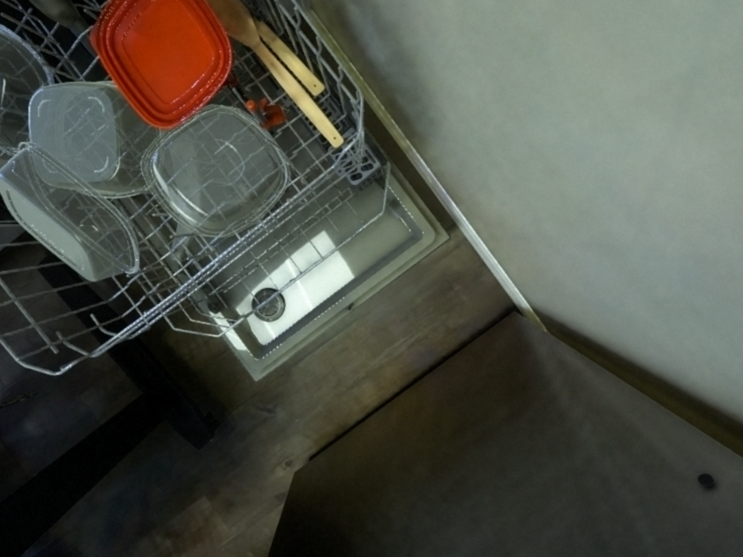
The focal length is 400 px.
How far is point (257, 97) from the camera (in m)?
1.001
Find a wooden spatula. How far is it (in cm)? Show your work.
Location: (283, 50)
Endpoints: (253, 20), (321, 93)
Apparent size = sqrt((321 - 253)^2 + (93 - 20)^2) = 100 px
Physical size: about 15.0 cm
Depth = focal length * physical size / apparent size = 400 * 15.0 / 100 = 60.0 cm
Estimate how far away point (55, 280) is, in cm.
106.8
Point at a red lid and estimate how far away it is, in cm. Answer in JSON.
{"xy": [181, 31], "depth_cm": 51.3}
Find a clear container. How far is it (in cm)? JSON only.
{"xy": [41, 179], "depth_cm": 51.6}
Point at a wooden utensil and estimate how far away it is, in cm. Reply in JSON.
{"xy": [231, 11], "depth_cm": 60.3}
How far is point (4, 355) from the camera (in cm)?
121.1
